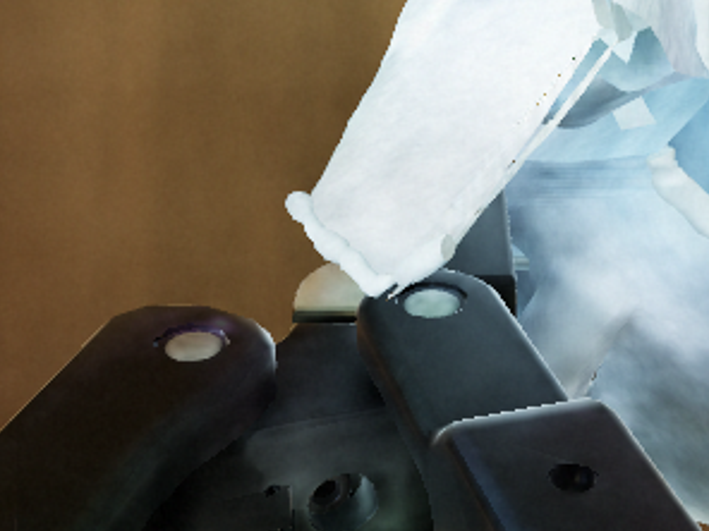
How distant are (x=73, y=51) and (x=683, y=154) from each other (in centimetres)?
8.6

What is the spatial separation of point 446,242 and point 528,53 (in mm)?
28

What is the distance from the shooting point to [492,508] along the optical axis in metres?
0.095

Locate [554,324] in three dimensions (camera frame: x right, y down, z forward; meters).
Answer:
(0.018, 0.005, 0.141)

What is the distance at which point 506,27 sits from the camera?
0.429 ft

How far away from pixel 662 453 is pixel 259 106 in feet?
0.267

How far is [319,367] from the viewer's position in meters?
0.126

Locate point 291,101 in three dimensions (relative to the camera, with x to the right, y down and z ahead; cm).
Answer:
(-0.8, -2.2, 21.0)

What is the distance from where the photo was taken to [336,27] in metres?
0.208

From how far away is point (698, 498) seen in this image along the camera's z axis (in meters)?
0.154

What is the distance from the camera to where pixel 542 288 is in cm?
14.3

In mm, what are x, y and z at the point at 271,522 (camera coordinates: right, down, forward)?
(-6, 20, 123)

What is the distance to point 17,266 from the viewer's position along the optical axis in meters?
0.208

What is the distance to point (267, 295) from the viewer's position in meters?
0.217

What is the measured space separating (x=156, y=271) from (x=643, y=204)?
0.313ft

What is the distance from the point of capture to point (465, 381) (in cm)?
11.4
